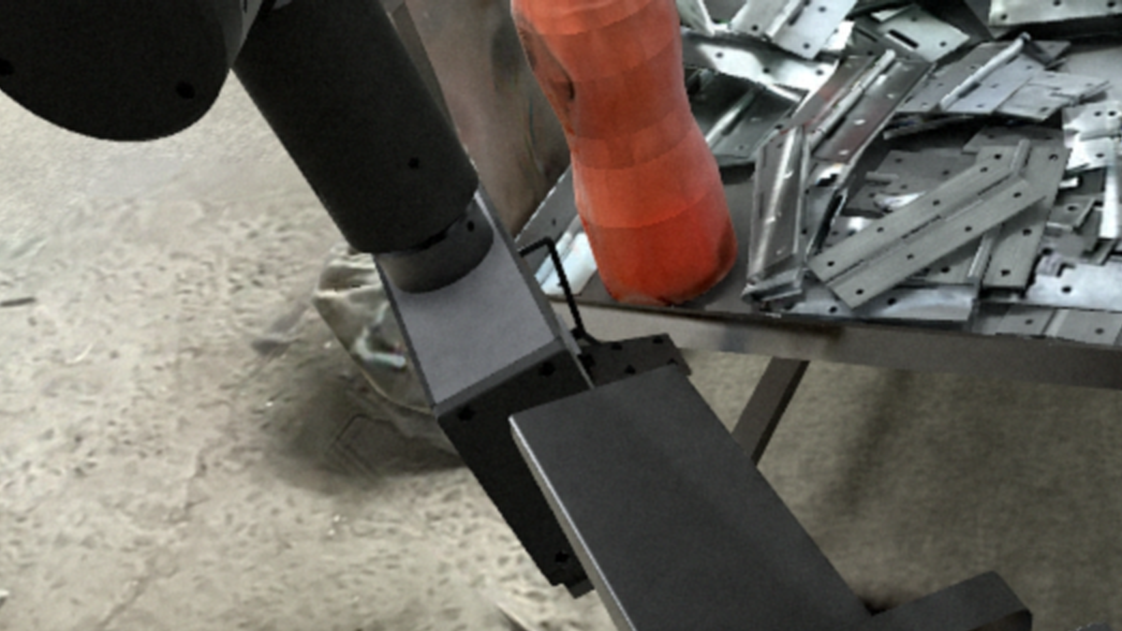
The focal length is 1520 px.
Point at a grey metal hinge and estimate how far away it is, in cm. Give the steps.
Pixel: (994, 204)
Edge pixels: (827, 287), (1020, 176)
Apparent size = sqrt((1020 - 827)^2 + (287 - 176)^2) = 223 px
True size: about 13.0 cm
Distance = focal length * true size / apparent size = 1520 * 13.0 / 223 = 88.6 cm
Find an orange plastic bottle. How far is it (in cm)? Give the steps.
Pixel: (670, 243)
Edge pixels: (570, 160), (694, 119)
Apparent size = sqrt((694 - 570)^2 + (160 - 119)^2) = 131 px
True size: about 7.4 cm
Distance = focal length * true size / apparent size = 1520 * 7.4 / 131 = 85.9 cm
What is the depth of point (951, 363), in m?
0.824
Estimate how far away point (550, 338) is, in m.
0.449
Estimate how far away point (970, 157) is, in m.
0.925
